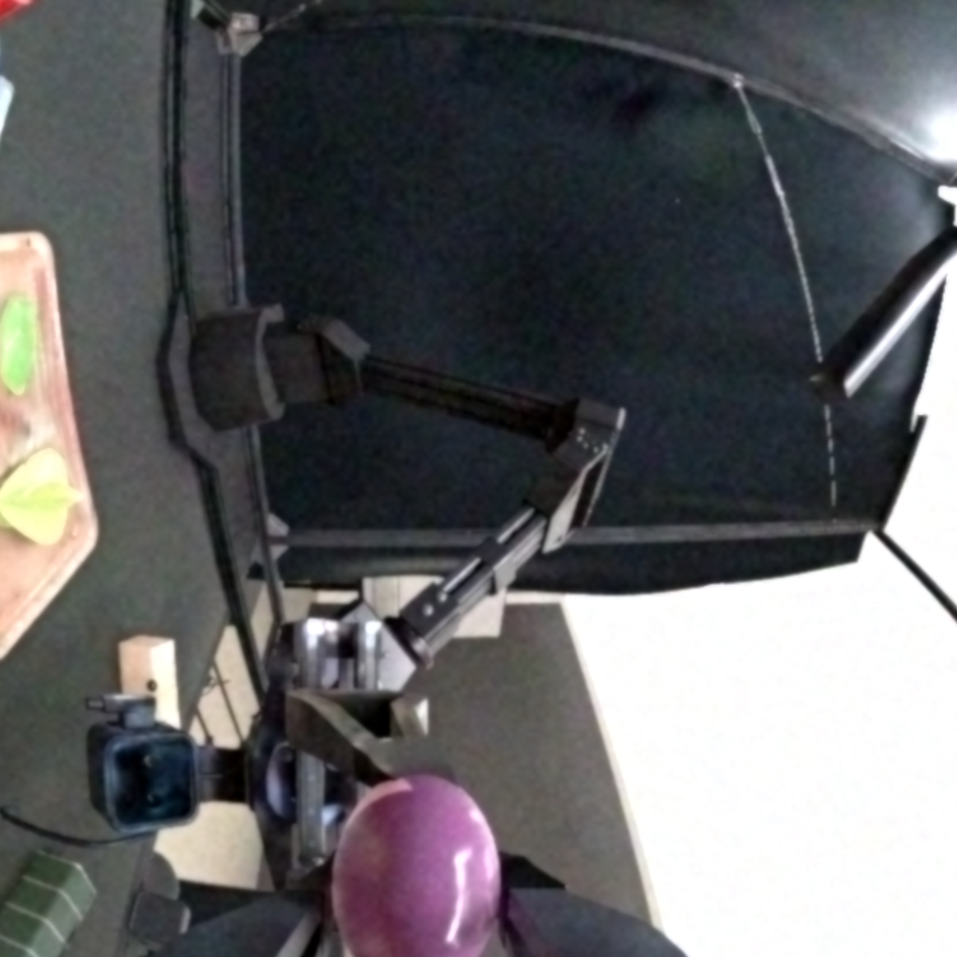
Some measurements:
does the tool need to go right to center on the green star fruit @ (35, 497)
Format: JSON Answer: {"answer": false}
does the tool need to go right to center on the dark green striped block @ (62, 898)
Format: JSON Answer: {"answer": false}
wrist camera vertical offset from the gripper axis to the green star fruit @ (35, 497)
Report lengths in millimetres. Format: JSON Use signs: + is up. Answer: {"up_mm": 103}
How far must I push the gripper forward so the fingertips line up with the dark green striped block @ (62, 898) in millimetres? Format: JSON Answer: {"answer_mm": 72}
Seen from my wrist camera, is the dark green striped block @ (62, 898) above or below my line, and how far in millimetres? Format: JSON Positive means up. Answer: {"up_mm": -133}
